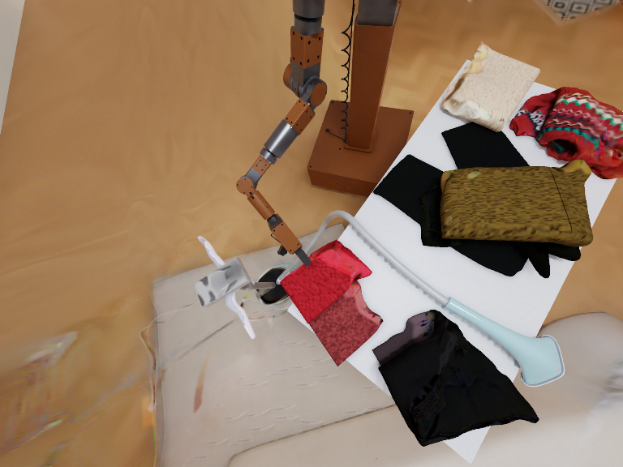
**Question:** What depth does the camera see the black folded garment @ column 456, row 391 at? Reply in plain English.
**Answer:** About 499mm.

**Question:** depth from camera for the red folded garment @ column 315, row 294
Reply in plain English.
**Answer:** Looks like 643mm.

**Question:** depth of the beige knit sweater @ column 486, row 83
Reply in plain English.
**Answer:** Maybe 739mm.

